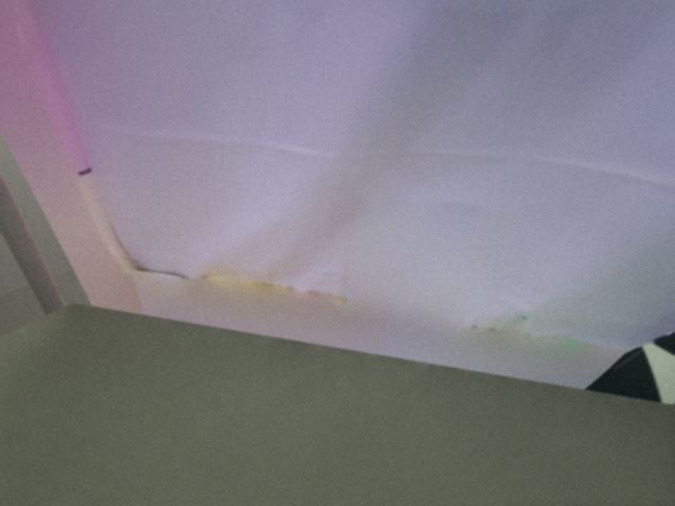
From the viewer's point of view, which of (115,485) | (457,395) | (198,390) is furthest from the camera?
(457,395)

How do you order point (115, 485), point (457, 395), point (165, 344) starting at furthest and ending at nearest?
point (165, 344)
point (457, 395)
point (115, 485)

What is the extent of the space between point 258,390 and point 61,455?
15.2cm

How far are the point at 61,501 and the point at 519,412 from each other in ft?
1.391

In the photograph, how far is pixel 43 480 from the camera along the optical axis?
0.515 feet

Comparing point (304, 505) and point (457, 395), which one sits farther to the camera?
point (457, 395)

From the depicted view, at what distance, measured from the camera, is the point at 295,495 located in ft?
0.538

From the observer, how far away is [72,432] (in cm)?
18.4

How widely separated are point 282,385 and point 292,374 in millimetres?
17

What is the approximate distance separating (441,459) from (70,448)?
1.066 ft

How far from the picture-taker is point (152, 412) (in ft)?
0.669

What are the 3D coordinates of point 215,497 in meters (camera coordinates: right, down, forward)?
(-0.093, 0.187, 0.159)

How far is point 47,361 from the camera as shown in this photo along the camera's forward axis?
0.238 metres

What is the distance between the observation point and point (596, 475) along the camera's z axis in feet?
0.648

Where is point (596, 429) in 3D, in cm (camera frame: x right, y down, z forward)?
(29.6, 20.2, 23.7)

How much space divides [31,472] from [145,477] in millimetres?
84

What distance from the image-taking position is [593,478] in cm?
19.6

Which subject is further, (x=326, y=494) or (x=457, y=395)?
(x=457, y=395)

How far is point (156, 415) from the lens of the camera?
0.202 meters

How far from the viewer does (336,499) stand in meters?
0.165

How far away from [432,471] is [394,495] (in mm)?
42

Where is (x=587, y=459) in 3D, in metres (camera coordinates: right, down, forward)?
(0.253, 0.208, 0.209)

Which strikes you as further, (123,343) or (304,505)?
(123,343)
